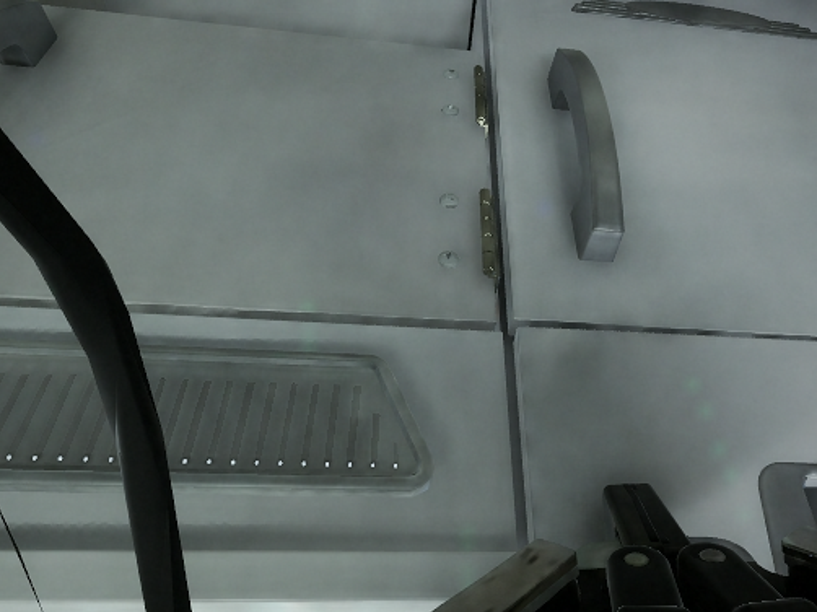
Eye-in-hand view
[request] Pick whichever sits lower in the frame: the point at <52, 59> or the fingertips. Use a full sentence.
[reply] The fingertips are lower in the frame.
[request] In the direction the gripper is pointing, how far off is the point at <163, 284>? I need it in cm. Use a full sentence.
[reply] The axial distance from the jaws to the point at <163, 284> is 4.5 cm.
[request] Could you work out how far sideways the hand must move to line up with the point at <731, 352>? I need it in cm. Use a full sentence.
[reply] Laterally, the point at <731, 352> lies away from the gripper tips by 4.7 cm to the right.
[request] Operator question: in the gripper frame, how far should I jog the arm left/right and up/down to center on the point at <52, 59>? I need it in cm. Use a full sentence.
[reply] To center the point at <52, 59> on the tool axis, the gripper moves 23.2 cm to the left and 15.4 cm up.
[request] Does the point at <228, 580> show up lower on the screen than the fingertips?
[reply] Yes.
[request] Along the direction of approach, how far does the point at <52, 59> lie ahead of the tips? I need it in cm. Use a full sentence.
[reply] The approach-axis offset between the TCP and the point at <52, 59> is 12.4 cm.
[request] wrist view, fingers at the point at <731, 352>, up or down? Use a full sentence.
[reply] Seen from the hand camera, aiming at the point at <731, 352> calls for a shift up.
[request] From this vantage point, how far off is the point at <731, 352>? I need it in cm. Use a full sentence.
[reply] The point at <731, 352> is at a depth of 21.2 cm.
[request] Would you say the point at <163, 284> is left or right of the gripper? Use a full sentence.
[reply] In the photo, the point at <163, 284> is found to the left of the gripper.
